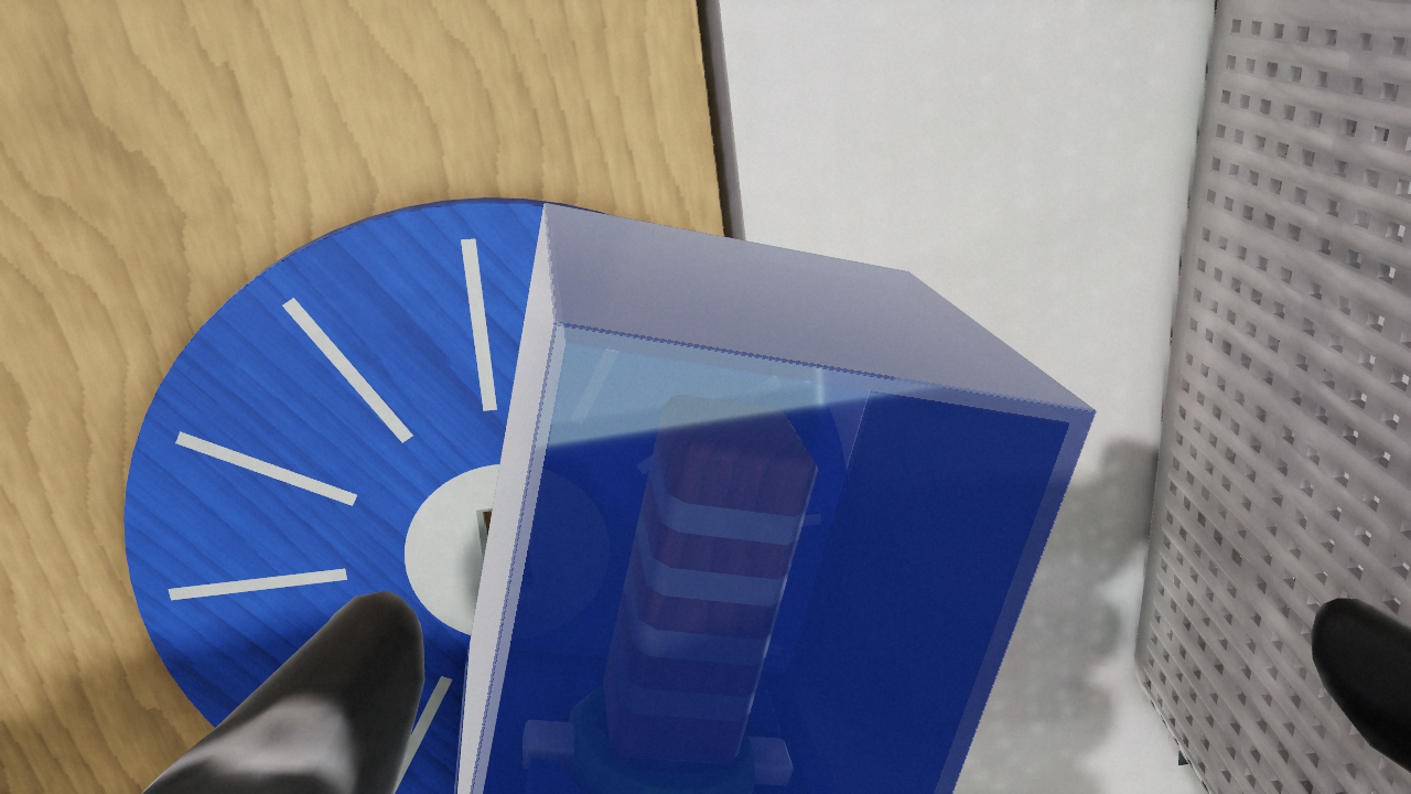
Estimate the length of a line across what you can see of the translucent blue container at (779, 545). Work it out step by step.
Physical size ≈ 6.1 cm
Edge pixels: (494, 497), (1029, 588)
Size in pixels = sqrt((1029 - 494)^2 + (588 - 497)^2) = 543 px
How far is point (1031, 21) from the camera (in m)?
0.149
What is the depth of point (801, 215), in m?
0.155
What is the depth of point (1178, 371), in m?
0.170
